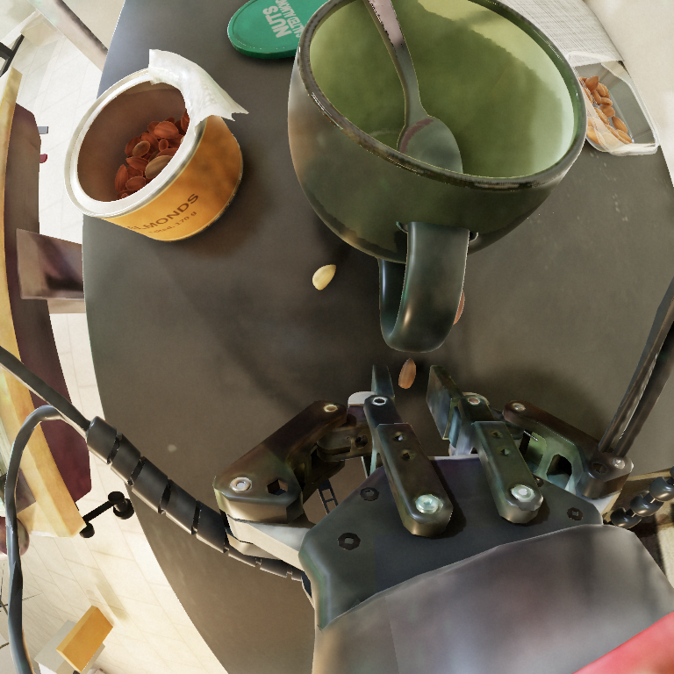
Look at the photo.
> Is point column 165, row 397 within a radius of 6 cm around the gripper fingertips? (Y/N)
N
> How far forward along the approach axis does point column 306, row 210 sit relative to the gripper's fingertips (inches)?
1.3 in
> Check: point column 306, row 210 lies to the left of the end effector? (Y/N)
Y
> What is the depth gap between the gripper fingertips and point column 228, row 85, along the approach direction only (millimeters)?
57 mm
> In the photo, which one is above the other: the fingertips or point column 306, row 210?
point column 306, row 210
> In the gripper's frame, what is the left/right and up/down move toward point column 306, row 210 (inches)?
left: 2.1 in, up: 3.5 in
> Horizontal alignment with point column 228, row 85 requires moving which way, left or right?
left
